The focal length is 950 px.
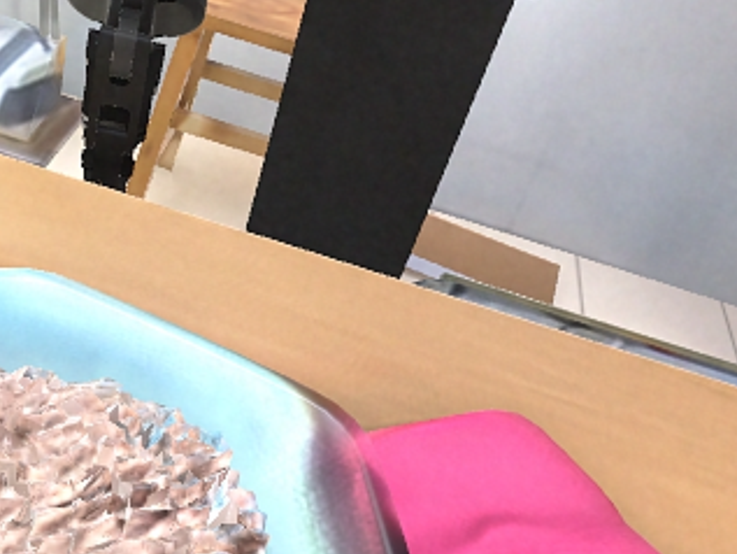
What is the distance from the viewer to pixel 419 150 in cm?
75.9

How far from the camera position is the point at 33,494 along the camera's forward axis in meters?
0.201

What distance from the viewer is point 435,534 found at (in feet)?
0.834

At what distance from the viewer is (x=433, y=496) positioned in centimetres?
26.6

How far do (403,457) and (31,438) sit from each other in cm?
10.8

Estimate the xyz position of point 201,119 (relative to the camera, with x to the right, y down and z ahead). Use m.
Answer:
(-0.259, -0.241, 1.465)

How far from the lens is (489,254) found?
1.842 meters

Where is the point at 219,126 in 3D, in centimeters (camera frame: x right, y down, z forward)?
(-23.0, -23.0, 146.6)

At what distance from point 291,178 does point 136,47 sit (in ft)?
1.160

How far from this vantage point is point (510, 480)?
0.280 meters

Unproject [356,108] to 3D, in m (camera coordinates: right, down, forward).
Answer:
(-0.010, -0.129, 0.745)

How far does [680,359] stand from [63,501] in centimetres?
40.5

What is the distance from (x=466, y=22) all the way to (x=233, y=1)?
82.7cm

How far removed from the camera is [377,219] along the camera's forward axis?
0.798m

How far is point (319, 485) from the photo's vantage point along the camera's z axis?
0.251m

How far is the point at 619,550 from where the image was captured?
269mm

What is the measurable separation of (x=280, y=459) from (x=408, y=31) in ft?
1.666
